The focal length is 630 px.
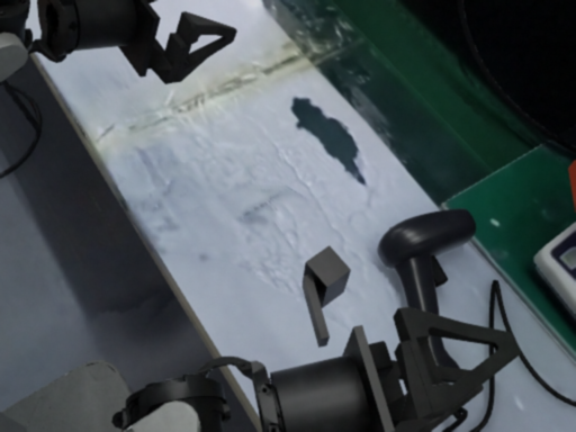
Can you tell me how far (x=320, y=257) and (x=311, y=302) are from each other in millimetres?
32

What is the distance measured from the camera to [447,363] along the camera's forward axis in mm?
611

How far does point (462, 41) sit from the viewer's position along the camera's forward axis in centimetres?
90.8

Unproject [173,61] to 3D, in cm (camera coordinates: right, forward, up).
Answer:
(-10.5, 57.6, 14.2)

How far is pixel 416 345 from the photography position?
0.373 metres

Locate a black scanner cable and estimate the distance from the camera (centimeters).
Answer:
[497, 291], 68.1 centimeters

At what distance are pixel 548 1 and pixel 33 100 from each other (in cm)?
133.1

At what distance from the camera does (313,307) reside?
0.439 metres

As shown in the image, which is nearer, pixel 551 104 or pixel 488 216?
pixel 488 216

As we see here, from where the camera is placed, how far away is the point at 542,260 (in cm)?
65.4

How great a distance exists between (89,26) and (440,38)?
1.795 ft

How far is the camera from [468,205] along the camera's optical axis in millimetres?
730

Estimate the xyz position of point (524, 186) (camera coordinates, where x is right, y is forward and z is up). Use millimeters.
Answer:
(282, 746, 36)

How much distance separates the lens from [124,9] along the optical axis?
0.555 metres

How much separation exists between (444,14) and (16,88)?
1.268m

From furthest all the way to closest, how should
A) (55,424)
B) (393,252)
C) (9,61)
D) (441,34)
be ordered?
1. (55,424)
2. (441,34)
3. (393,252)
4. (9,61)

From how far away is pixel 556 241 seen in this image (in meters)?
0.648

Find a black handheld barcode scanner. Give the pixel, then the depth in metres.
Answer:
[416, 241], 0.645 metres

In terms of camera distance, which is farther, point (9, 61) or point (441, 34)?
point (441, 34)
